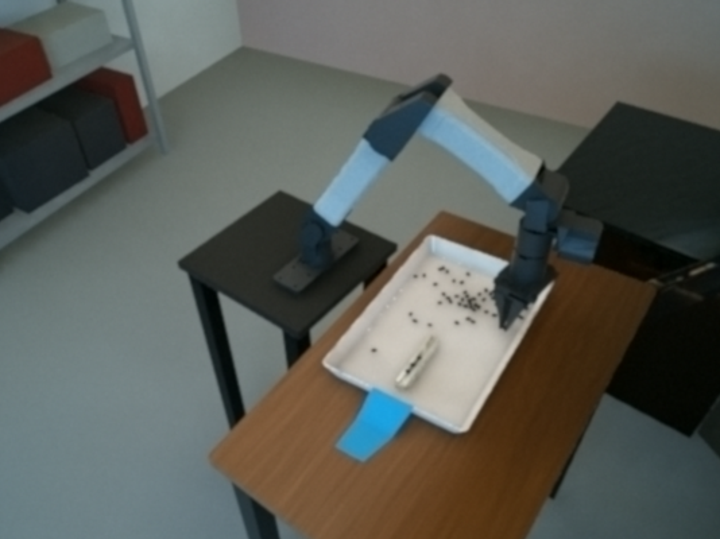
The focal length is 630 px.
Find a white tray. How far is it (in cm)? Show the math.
Position in the image: (442, 390)
Opposite edges: (381, 291), (505, 364)
Span in pixels = sqrt((505 - 381)**2 + (364 - 291)**2) = 144 px
True span ~ 26.0 cm
Distance from the camera = focal length * true span / span in pixels = 630 * 26.0 / 144 = 113.8 cm
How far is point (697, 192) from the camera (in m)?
1.66
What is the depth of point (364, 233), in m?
1.34
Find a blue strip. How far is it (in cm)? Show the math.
Position in the image: (375, 434)
Opposite edges: (355, 456), (393, 396)
Span in pixels = sqrt((393 - 355)**2 + (456 - 396)**2) = 71 px
True span ~ 11.1 cm
Distance from the camera = focal length * true span / span in pixels = 630 * 11.1 / 71 = 98.5 cm
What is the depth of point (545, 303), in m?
1.17
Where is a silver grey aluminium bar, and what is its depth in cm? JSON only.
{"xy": [425, 346], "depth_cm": 108.2}
